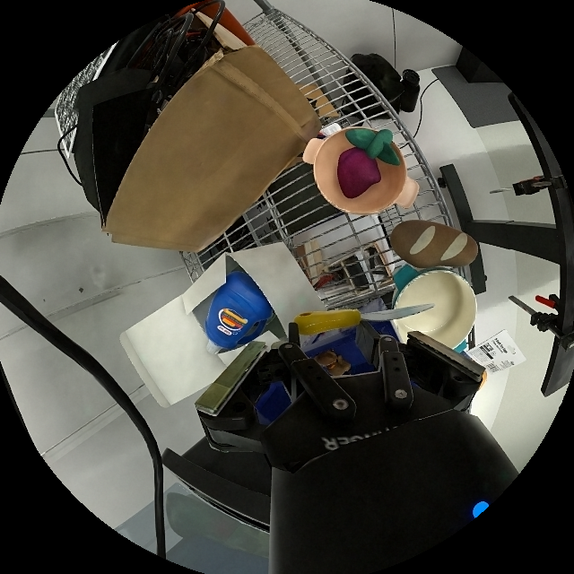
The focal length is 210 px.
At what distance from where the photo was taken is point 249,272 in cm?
22.3

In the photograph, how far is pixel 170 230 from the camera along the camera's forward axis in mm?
310

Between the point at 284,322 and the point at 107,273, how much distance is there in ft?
3.18

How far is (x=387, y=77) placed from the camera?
427 mm

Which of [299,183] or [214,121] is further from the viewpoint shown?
[299,183]

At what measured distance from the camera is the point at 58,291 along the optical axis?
0.47 meters

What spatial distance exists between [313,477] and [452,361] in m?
0.10

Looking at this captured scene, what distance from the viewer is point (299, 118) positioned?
202mm

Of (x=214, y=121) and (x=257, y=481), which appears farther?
(x=257, y=481)

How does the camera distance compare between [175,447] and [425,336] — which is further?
[175,447]

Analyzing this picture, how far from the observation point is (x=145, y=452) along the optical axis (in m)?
0.53

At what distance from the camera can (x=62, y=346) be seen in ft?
0.10

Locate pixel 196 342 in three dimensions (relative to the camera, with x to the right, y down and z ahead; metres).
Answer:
(-0.135, 0.083, 0.281)

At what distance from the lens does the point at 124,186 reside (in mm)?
183

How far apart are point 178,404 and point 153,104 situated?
3.552 ft

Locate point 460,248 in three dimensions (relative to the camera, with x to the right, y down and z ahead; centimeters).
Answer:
(20.5, -4.5, 17.9)

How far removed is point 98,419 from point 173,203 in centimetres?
89.1
